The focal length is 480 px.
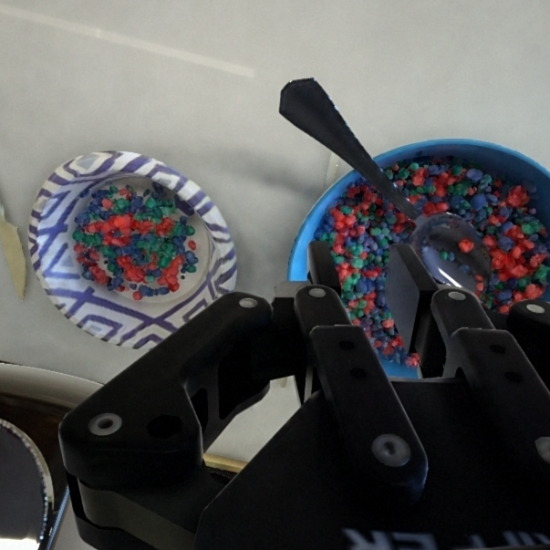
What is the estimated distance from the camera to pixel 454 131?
30.9 cm

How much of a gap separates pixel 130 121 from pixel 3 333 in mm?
222

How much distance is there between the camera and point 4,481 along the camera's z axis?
0.29 metres

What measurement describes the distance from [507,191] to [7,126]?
330 mm

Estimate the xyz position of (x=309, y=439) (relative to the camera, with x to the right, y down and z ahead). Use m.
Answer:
(0.006, 0.029, 0.083)

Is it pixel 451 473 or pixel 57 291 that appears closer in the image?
pixel 451 473

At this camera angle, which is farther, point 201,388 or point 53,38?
point 53,38

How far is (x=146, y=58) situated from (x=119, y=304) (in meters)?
0.18

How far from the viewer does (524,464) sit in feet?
0.24

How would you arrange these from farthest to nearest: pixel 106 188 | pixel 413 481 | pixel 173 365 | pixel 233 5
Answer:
pixel 106 188 → pixel 233 5 → pixel 173 365 → pixel 413 481

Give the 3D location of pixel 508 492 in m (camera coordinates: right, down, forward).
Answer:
(0.036, 0.034, 0.074)

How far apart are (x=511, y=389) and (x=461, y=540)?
3.0 cm

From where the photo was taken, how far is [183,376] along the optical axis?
0.09 metres

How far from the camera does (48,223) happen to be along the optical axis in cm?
33.4

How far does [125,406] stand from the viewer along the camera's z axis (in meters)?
0.09

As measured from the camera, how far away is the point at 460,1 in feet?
0.91

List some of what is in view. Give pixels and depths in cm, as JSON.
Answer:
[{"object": "silver spoon", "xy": [448, 230], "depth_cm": 30.7}]

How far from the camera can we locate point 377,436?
0.07 metres
